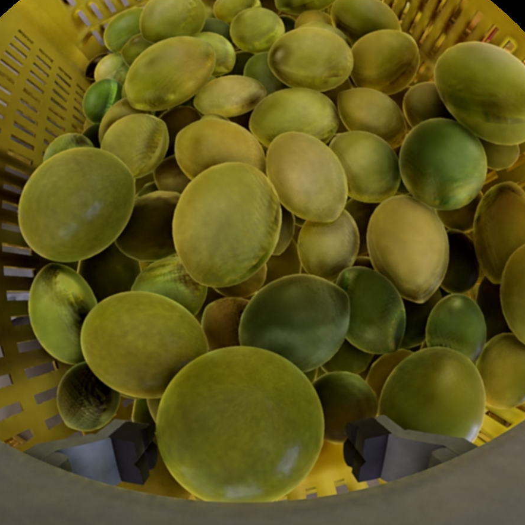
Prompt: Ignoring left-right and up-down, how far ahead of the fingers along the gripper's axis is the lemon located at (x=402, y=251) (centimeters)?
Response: 2.4 cm

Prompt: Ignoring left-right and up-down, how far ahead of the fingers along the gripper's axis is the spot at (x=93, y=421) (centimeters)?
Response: 2.3 cm

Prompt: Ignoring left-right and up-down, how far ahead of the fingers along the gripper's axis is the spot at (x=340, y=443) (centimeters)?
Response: 2.4 cm

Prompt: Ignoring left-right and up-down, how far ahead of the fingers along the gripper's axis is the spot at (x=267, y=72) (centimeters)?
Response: 4.7 cm

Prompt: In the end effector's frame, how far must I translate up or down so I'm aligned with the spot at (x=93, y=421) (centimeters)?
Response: 1.1 cm down

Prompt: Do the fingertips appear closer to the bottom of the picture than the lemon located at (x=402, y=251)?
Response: Yes

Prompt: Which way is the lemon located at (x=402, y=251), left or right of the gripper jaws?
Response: Right

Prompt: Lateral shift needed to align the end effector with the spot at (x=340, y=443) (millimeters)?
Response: 44 mm right

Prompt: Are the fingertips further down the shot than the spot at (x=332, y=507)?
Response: No

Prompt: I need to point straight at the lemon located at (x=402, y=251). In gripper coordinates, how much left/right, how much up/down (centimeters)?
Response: 7.4 cm right and 7.6 cm up

